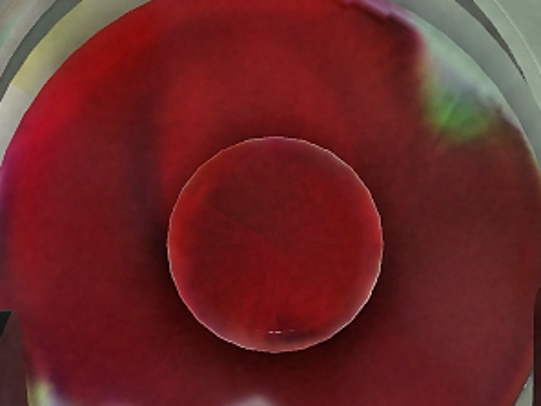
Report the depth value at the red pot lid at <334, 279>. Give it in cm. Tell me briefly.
19.1 cm, roughly.
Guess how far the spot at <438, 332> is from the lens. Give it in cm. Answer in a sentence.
The camera is 21.0 cm from the spot at <438, 332>.
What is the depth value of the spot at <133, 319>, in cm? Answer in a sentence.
The depth is 20.9 cm.
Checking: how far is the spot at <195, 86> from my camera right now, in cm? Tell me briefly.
21.1 cm.
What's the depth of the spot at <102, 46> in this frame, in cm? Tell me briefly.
Roughly 21.6 cm.
